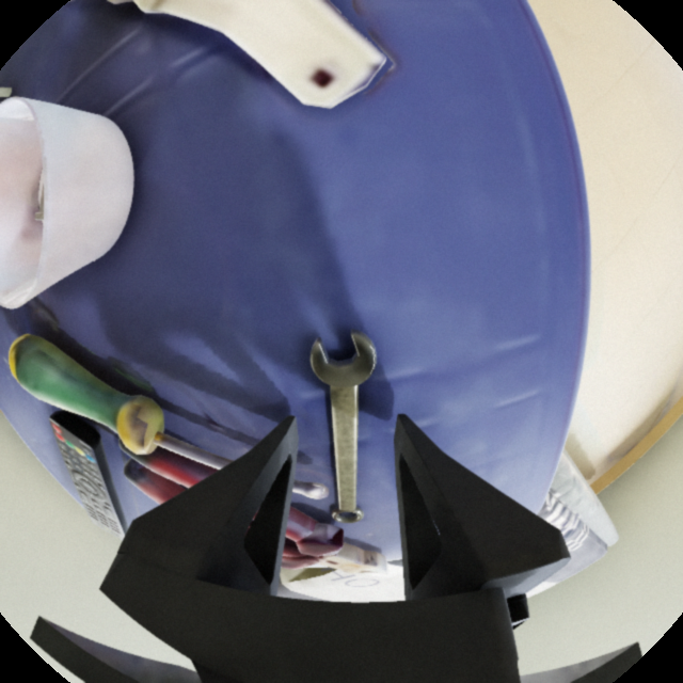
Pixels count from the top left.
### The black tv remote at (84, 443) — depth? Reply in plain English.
Its depth is about 11.9 cm.

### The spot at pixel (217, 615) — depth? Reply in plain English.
Its depth is about 3.0 cm.

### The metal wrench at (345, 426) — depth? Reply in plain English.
Its depth is about 11.3 cm.

